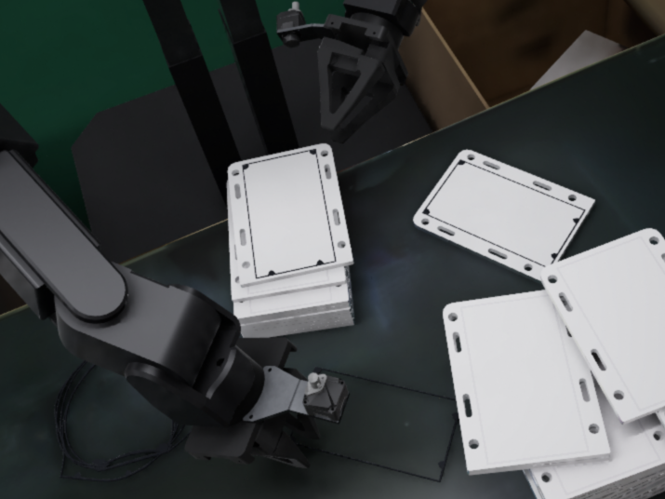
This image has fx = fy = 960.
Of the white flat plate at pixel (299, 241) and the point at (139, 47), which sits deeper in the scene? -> point at (139, 47)
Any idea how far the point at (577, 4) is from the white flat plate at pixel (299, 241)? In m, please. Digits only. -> 1.17
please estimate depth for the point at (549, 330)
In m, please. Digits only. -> 0.76
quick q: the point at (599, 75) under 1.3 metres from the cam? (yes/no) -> yes
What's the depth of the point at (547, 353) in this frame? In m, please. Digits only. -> 0.75
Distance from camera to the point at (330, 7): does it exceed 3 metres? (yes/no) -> no
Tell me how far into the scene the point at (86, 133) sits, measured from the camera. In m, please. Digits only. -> 1.76
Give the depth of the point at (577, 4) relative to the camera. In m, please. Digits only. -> 1.83
